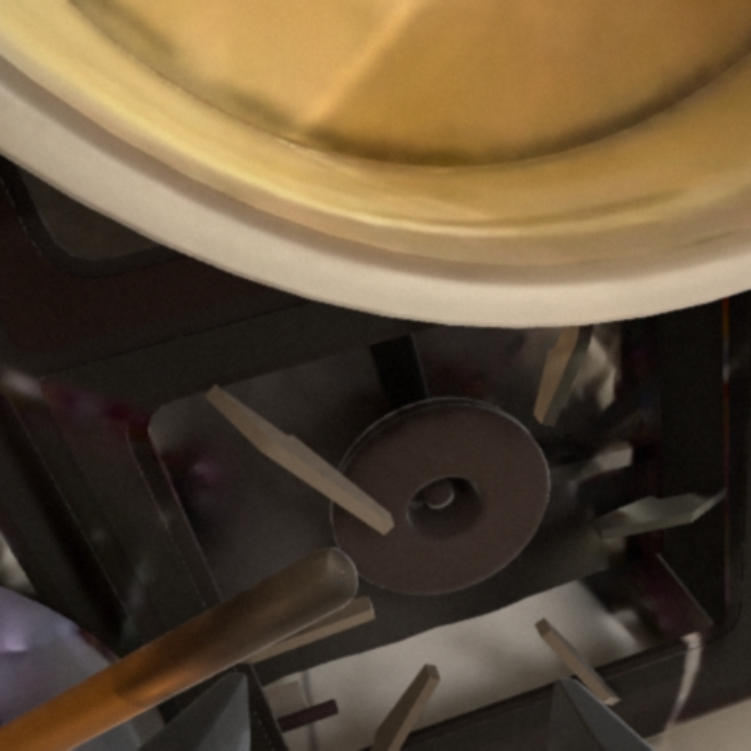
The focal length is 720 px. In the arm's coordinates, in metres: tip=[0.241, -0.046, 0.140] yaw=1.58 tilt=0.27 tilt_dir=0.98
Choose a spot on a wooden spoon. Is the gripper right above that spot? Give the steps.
Wooden spoon: at (125, 693)
Spot straight below the gripper: (293, 285)
Error right in the picture ≈ -0.057 m
Error up in the picture ≈ -0.072 m
Picture right, in the arm's axes = (cos(yaw), sin(yaw)) = (cos(1.58), sin(1.58)) = (-0.009, 1.000)
Picture up, in the arm's axes = (-sin(yaw), cos(yaw)) = (-1.000, -0.009)
Move = error right · picture right + error up · picture up = -0.057 · (-0.009, 1.000) + (-0.072) · (-1.000, -0.009) = (0.073, -0.056) m
Target = tip + move = (0.241, -0.046) + (0.073, -0.056) = (0.314, -0.102) m
Length of the move = √(0.073² + (-0.056)²) = 0.092 m
Lined up (within 0.02 m)? 0.092 ≥ 0.02, so no
